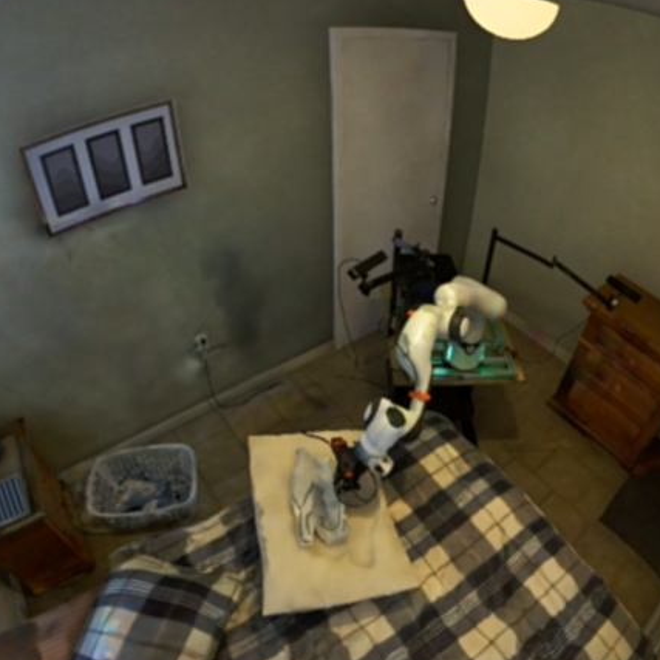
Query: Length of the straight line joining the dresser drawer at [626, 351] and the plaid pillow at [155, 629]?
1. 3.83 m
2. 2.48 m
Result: 2
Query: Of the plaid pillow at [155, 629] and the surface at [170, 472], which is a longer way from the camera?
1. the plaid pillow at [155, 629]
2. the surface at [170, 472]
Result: 2
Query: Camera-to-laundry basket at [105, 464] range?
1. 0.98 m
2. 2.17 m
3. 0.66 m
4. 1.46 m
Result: 2
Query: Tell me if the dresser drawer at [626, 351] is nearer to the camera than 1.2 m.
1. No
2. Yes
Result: 1
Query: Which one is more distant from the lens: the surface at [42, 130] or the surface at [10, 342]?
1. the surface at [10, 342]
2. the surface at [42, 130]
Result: 1
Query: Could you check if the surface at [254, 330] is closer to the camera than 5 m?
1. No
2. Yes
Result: 2
